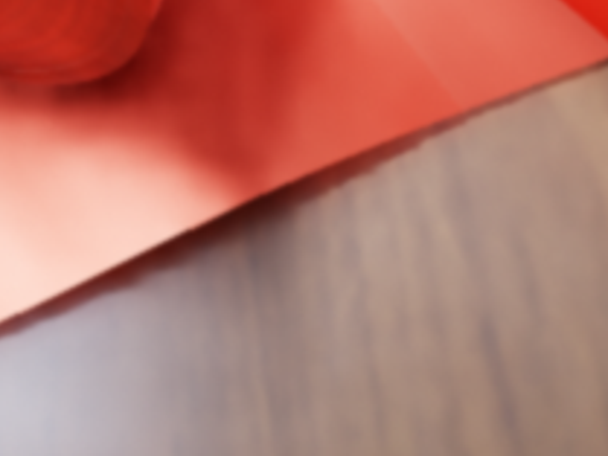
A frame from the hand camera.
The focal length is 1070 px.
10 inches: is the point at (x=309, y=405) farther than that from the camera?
nope
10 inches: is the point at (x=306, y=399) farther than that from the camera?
nope
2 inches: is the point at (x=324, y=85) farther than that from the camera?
yep
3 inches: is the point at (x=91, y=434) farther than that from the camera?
yep
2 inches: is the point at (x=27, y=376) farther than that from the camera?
yep
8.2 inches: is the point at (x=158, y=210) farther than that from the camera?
nope
